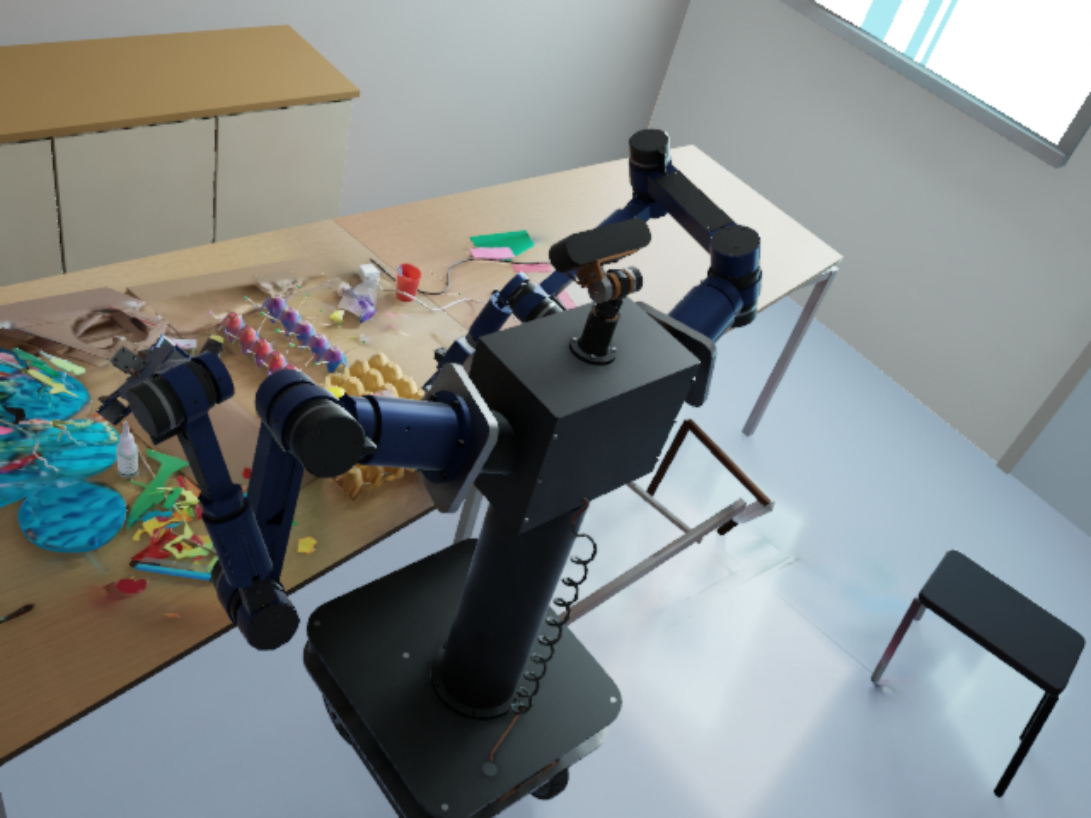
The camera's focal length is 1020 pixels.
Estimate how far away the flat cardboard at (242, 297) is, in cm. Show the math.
True span ~ 39.2 cm
Edge pixels: (155, 312), (332, 282)
Apparent span = sqrt((332 - 155)**2 + (312 - 282)**2) = 180 px
Depth = focal length * true span / apparent span = 1020 * 39.2 / 180 = 222.1 cm
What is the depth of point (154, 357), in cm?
136.4
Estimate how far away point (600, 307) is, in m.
1.418
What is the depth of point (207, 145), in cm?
261.5
